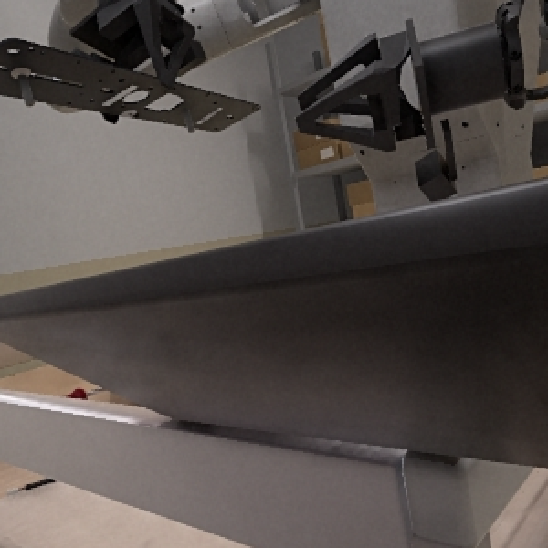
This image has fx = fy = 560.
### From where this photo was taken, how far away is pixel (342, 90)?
42.8cm

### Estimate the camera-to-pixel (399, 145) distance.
78.6cm

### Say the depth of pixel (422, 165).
50.4cm

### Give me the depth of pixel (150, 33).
51.1cm

